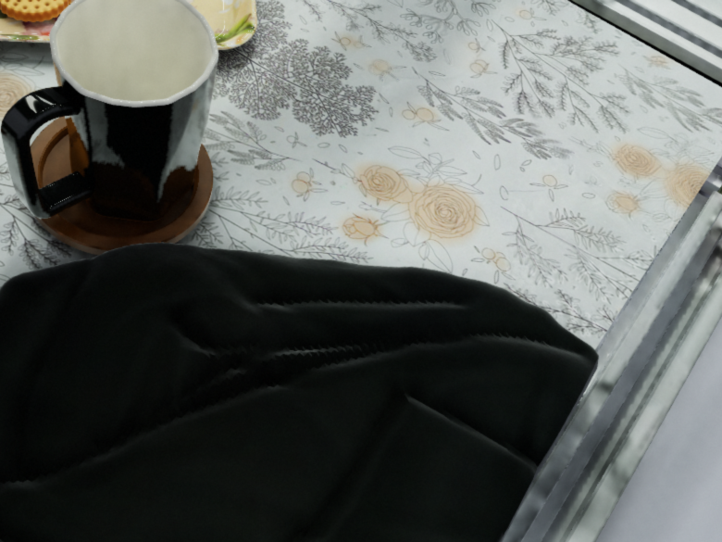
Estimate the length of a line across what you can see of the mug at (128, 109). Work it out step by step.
True span ~ 10.3 cm
Edges: (12, 105), (209, 112)
Apparent span = sqrt((209 - 12)**2 + (112 - 105)**2) = 197 px
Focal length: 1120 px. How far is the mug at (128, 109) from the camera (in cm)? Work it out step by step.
Distance = focal length * true span / apparent span = 1120 * 10.3 / 197 = 58.6 cm
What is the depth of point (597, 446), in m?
0.660
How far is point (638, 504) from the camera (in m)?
0.572
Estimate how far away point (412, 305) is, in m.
0.600
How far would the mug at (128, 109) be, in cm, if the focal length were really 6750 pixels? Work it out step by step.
Distance = focal length * true span / apparent span = 6750 * 10.3 / 197 = 352.9 cm
